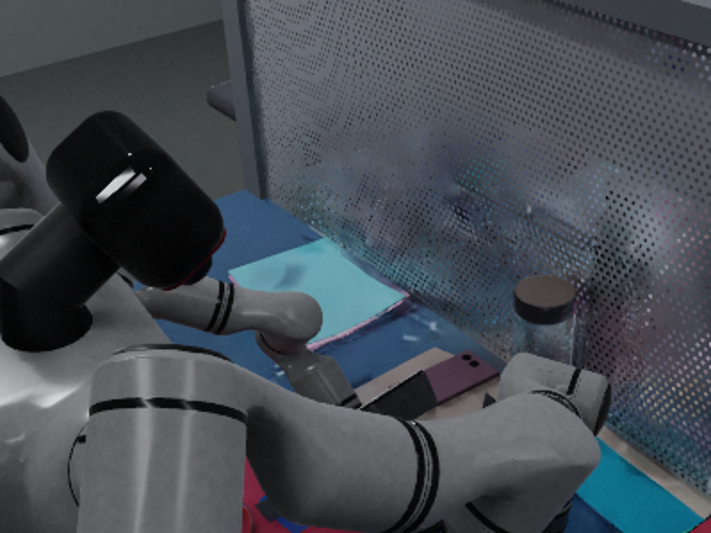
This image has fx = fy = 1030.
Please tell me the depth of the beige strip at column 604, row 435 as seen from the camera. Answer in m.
1.339 metres, roughly.
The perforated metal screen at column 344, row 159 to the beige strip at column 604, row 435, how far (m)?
About 0.626 metres apart.
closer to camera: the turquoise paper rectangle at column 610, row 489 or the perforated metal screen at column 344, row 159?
The turquoise paper rectangle, by the look of it.
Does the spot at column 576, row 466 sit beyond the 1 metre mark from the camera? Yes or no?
No.
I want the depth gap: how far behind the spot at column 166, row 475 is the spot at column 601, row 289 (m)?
It's 0.788 metres farther away.
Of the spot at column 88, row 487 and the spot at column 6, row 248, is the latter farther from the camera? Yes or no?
Yes.
